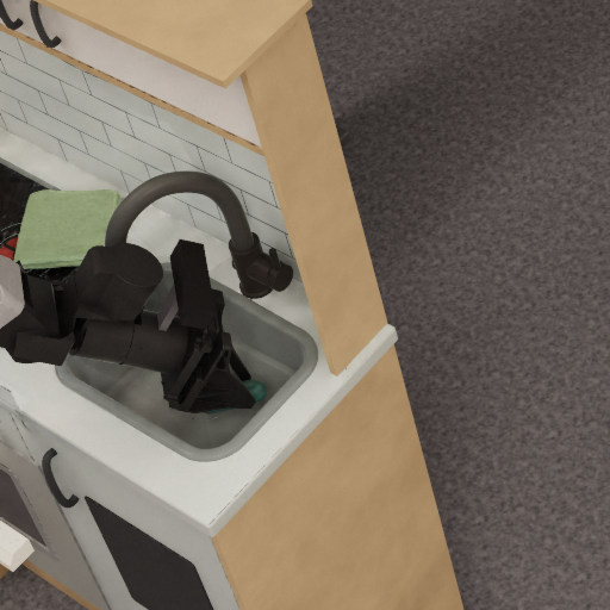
farther one between the spot at (602, 184) and the spot at (402, 431)	spot at (602, 184)
farther-by the spot at (383, 257) vs the spot at (324, 585) (m)	0.82
farther item, the tap @ (282, 277) vs the spot at (576, 605)	spot at (576, 605)
the spot at (307, 522) depth from viewpoint (m)	2.11
Euclidean distance the tap @ (282, 277) to the spot at (576, 605) (m)	0.72
distance camera to the spot at (29, 529) (m)	2.42
